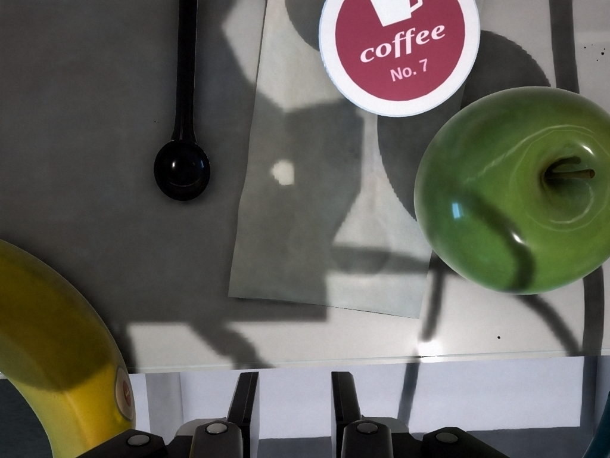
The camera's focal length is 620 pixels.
dist the black measuring spoon at column 184, row 161 to pixel column 165, row 114: 0.8 inches
depth offset the black measuring spoon at column 184, row 161 relative to pixel column 547, row 107: 2.3 inches
lens-to-green apple at column 548, row 173 distance: 7.6 inches
how much farther pixel column 420, row 377 is than pixel column 489, row 163: 10.3 inches
pixel column 71, row 292 depth value: 9.5 inches
nearer of pixel column 22, row 417 and pixel column 158, row 389: pixel column 158, row 389
sensor-to-pixel column 165, row 114 distance: 9.5 inches
